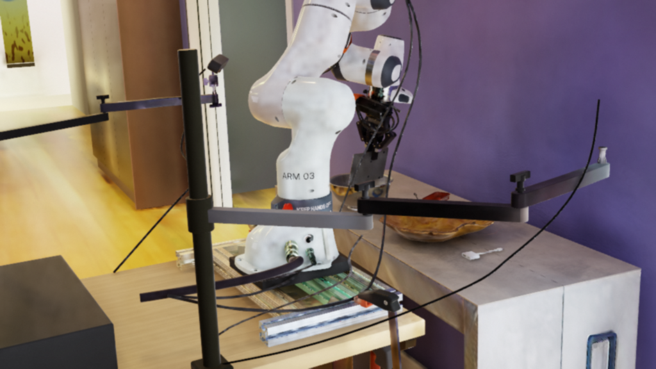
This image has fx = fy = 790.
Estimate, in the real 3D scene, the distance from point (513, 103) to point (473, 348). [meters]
0.80
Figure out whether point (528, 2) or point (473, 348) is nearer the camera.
point (473, 348)
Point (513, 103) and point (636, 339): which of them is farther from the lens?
point (513, 103)
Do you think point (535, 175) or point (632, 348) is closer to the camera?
point (632, 348)
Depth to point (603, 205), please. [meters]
1.92
